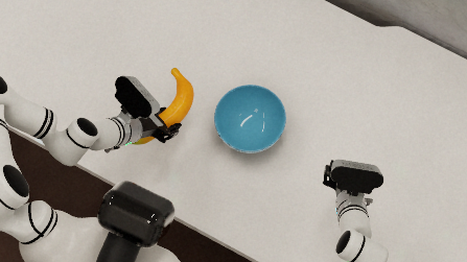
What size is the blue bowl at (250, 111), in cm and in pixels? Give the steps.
Physical span ≈ 14.3 cm
Edges: (225, 143), (274, 94)
Span in pixels = sqrt((274 - 225)^2 + (143 - 94)^2) = 69 px
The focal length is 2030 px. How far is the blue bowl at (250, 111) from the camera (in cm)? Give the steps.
Depth = focal length * physical span / span in pixels = 2030 * 14.3 / 69 = 420.7 cm
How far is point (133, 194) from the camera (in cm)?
348.1
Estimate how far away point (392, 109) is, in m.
4.225
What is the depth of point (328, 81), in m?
4.253
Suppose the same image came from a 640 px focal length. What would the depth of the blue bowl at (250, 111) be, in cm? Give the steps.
Depth = focal length * physical span / span in pixels = 640 * 14.3 / 69 = 132.6 cm
